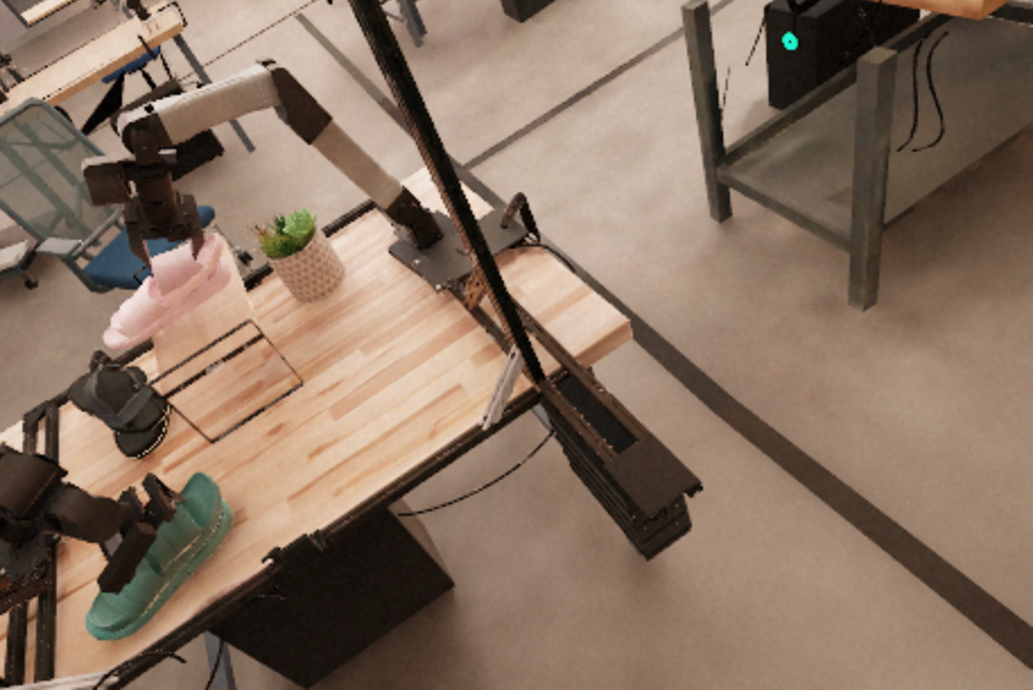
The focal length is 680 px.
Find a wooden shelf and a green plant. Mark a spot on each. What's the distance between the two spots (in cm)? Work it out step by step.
Wooden shelf: at (175, 356), depth ~ 121.3 cm
Green plant: at (315, 279), depth ~ 138.8 cm
Gap in the image plane ~ 26.3 cm
Depth gap = 138.8 - 121.3 = 17.5 cm
Distance = sqrt(gap in the image plane**2 + depth gap**2) = sqrt(26.3**2 + 17.5**2) = 31.6 cm
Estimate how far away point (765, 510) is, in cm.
161.6
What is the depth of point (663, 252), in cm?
231.8
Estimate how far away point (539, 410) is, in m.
1.83
